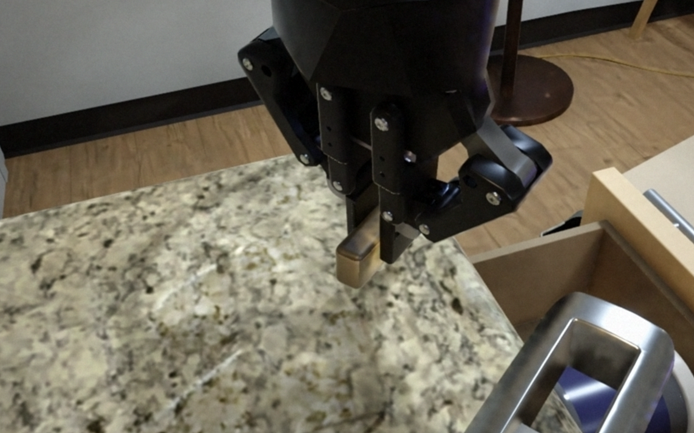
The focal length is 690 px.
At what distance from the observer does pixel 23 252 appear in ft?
1.26

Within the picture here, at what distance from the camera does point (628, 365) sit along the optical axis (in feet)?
0.36

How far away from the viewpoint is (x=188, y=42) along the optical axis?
1.90 m

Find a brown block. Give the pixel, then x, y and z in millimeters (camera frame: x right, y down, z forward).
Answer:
[363, 247], at (7, 14, 311)

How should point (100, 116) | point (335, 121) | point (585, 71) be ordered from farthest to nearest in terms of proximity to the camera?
point (585, 71)
point (100, 116)
point (335, 121)

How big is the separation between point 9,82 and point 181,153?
18.69 inches

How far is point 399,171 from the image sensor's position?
0.846 ft

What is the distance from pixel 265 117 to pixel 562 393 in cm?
172.4

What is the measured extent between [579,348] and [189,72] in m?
1.95

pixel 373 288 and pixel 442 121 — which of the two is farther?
pixel 373 288

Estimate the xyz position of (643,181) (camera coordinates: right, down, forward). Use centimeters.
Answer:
(24.6, -2.9, 57.3)

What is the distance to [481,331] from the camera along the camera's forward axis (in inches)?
12.85

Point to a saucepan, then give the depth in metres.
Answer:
[518, 394], 0.102 metres

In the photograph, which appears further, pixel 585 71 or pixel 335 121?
pixel 585 71

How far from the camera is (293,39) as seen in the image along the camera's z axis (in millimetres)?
212

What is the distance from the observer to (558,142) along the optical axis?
73.39 inches

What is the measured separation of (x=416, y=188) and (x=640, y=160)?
5.510 feet

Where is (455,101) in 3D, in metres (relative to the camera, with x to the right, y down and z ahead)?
(0.035, -0.037, 0.222)

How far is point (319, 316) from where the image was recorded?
338mm
